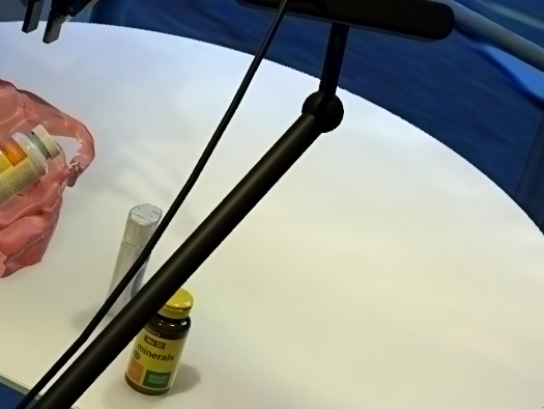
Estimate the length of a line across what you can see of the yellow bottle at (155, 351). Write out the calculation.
Real span: about 5.0 cm
Opposite edges: (132, 344), (180, 359)
Span in pixels = sqrt((180 - 132)^2 + (359 - 344)^2) = 50 px
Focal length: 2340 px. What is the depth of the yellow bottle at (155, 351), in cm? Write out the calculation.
Depth = focal length * real span / span in pixels = 2340 * 5.0 / 50 = 234.0 cm
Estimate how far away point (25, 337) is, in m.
2.378
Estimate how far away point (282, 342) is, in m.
2.493
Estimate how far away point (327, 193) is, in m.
2.796
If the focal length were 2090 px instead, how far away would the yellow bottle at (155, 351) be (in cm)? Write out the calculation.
Depth = focal length * real span / span in pixels = 2090 * 5.0 / 50 = 209.0 cm
